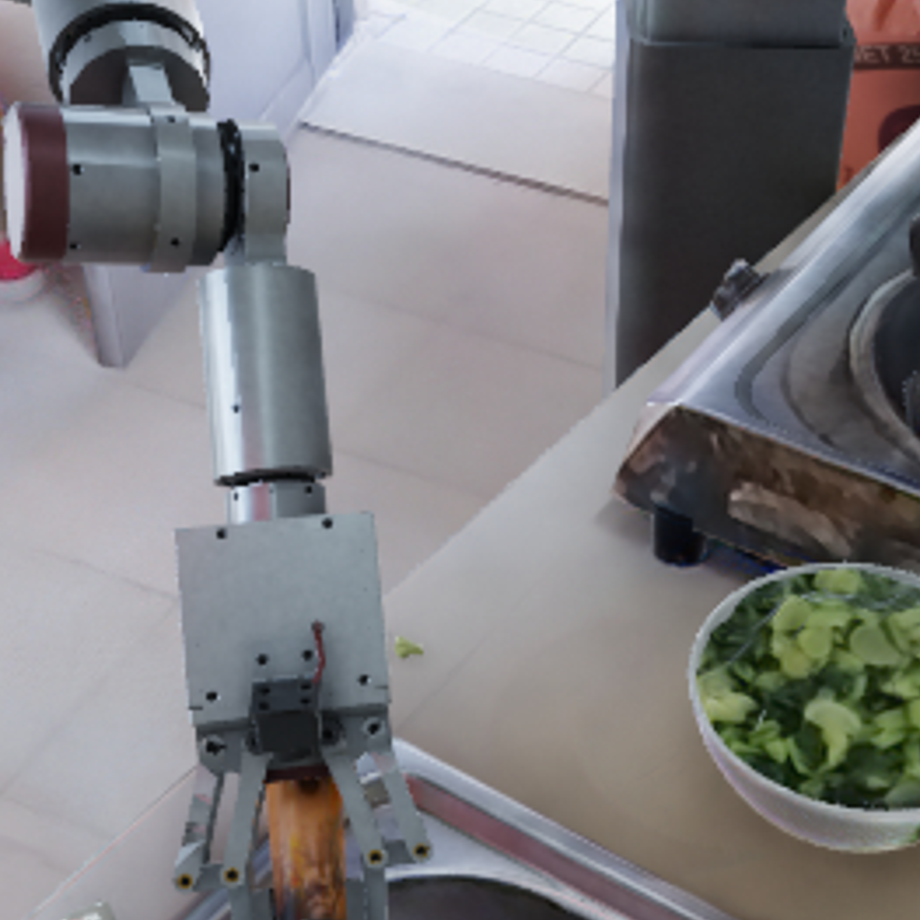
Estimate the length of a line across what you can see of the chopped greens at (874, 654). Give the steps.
Actual size ~ 4.8 cm
Opposite edges: (815, 624), (908, 671)
Size in pixels = sqrt((908 - 815)**2 + (671 - 624)**2) = 104 px
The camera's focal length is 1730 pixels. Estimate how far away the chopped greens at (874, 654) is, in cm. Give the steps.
Distance = focal length * actual size / size in pixels = 1730 * 4.8 / 104 = 79.8 cm
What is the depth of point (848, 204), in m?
1.048
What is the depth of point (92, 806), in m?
1.626
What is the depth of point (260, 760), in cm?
70.7
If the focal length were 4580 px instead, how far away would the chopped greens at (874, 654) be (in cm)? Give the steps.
Distance = focal length * actual size / size in pixels = 4580 * 4.8 / 104 = 211.4 cm
